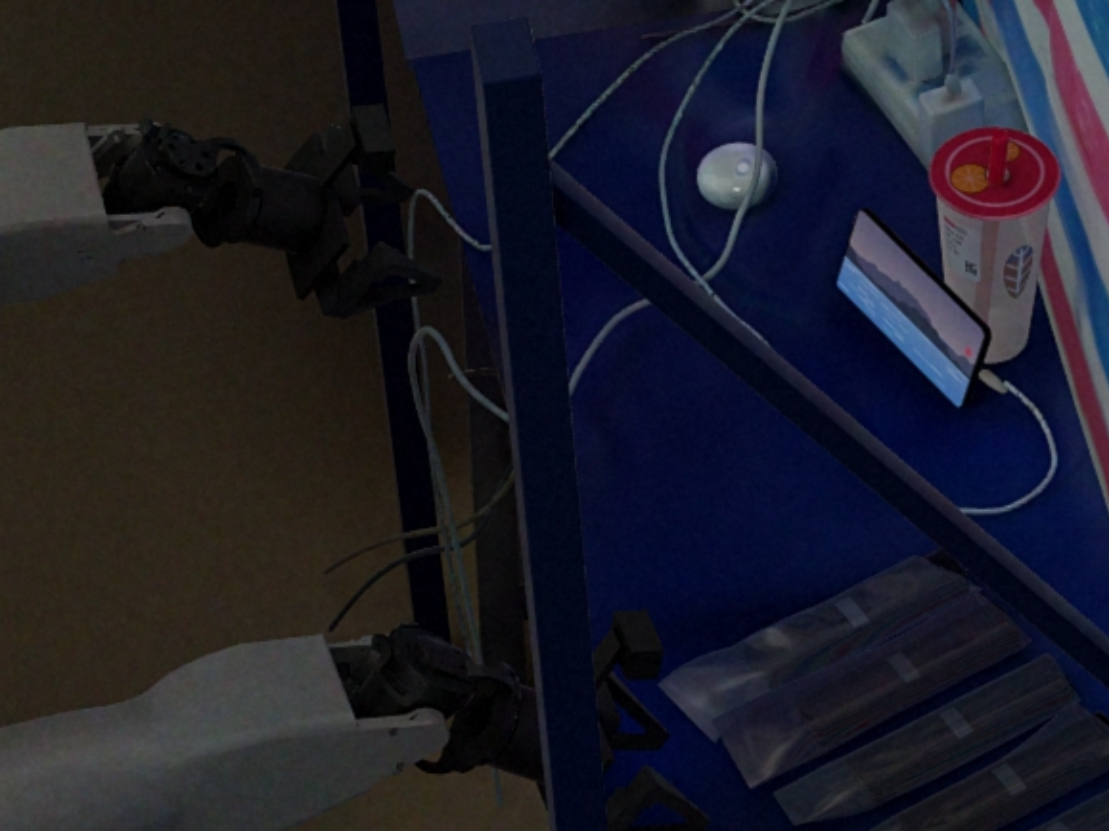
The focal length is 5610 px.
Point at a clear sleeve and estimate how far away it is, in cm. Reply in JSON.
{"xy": [880, 772], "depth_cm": 385.4}
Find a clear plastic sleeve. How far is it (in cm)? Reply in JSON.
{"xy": [935, 590], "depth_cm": 396.1}
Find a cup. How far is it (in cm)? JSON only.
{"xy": [1000, 226], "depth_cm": 399.6}
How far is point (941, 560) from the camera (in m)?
3.977
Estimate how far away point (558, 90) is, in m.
4.326
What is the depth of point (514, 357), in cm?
291.3
